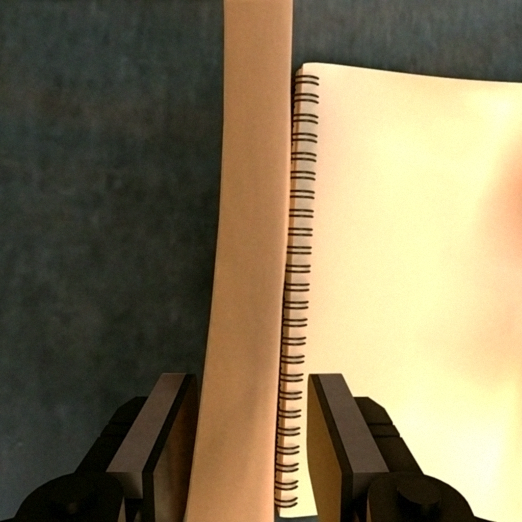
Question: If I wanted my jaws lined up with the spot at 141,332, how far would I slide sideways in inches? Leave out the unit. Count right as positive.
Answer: -2.0

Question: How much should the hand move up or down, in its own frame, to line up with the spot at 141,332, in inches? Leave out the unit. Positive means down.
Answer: 0.6

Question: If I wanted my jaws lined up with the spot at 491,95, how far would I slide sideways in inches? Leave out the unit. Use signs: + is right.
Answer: 4.2

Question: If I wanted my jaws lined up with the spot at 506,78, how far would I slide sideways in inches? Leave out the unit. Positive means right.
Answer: 5.2

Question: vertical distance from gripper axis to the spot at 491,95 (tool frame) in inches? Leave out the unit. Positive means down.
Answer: -3.5

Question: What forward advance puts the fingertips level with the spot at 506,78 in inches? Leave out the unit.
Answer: 6.7

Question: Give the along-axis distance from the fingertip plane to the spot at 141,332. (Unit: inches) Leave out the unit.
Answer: 4.2

